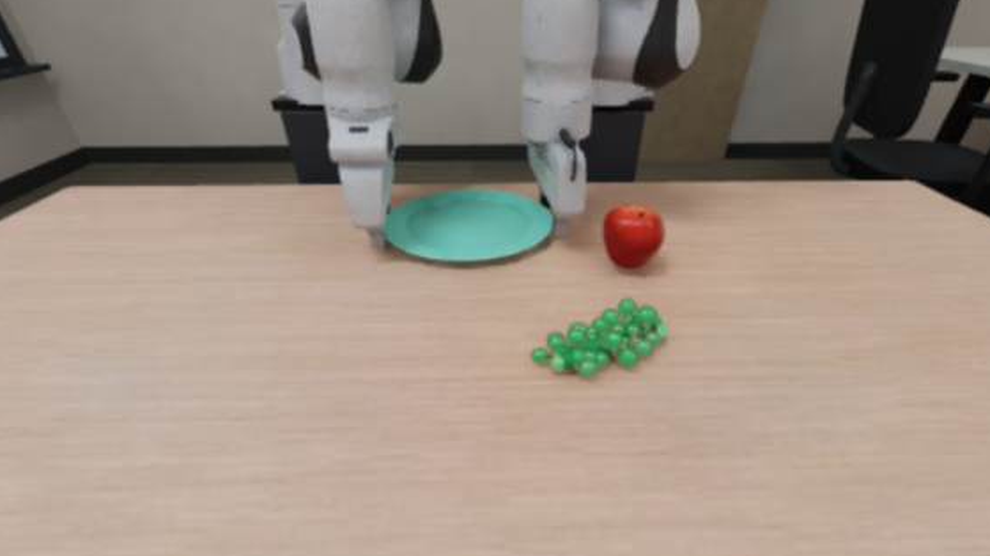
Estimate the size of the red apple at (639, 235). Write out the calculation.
True span ≈ 7.2 cm
Endpoints: (603, 242), (665, 230)
Span in pixels = √((665 - 603)² + (242 - 230)²) = 63 px
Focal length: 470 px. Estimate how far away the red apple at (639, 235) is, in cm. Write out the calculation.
Depth = focal length × true span / span in pixels = 470 × 7.2 / 63 = 53.7 cm
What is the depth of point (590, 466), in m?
0.355
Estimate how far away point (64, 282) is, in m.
0.570
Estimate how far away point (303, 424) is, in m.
0.389
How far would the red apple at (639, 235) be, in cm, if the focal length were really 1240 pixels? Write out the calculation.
Depth = focal length × true span / span in pixels = 1240 × 7.2 / 63 = 141.7 cm
